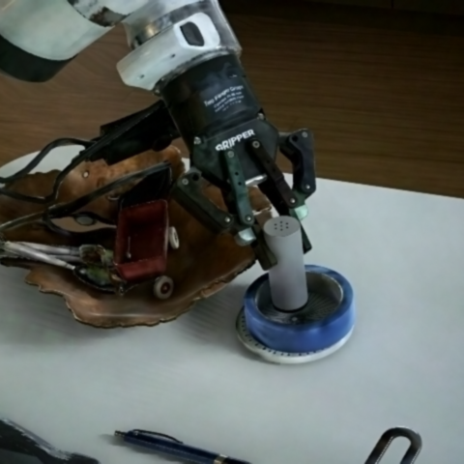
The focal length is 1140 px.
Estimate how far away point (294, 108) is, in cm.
285.0
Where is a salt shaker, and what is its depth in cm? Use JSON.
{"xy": [284, 230], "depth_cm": 95.6}
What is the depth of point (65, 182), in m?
1.198
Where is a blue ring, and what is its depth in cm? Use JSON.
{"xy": [325, 285], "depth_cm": 102.0}
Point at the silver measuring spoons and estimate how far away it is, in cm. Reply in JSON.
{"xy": [51, 254], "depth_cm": 109.1}
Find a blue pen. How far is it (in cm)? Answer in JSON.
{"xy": [138, 434], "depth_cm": 91.5}
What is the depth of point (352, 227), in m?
1.124
